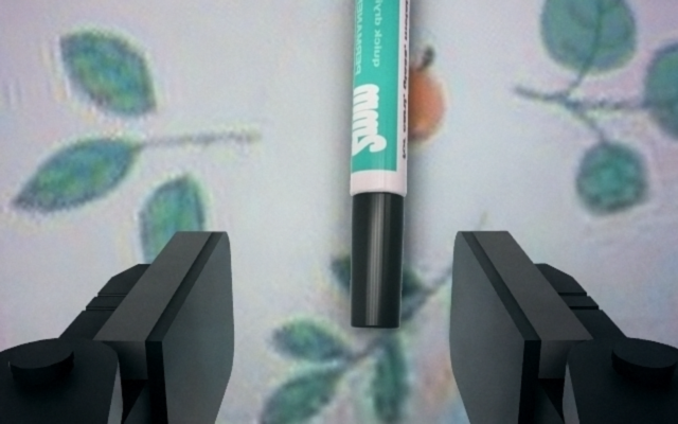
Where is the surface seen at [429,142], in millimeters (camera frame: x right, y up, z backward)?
(27, 21, -217)

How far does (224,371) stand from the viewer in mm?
99

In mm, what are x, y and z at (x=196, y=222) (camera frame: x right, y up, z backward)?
(-42, -3, -213)

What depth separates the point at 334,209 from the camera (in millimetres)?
213

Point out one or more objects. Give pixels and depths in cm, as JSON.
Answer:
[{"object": "white teal marker", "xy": [380, 47], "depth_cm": 20.5}]

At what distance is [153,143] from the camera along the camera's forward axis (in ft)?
0.71

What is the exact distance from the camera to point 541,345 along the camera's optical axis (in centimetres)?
6.7

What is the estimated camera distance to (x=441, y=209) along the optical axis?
0.701 ft

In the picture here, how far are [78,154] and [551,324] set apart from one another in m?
0.18

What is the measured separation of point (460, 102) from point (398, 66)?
26 mm

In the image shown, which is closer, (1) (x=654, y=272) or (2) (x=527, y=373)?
(2) (x=527, y=373)

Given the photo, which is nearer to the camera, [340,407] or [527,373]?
[527,373]

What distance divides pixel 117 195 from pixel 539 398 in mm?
171

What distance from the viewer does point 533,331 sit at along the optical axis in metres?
0.07

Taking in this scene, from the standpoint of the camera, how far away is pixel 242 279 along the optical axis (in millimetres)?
210

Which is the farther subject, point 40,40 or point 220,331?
point 40,40

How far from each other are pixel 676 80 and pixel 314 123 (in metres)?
0.11

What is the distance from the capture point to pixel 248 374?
206 mm
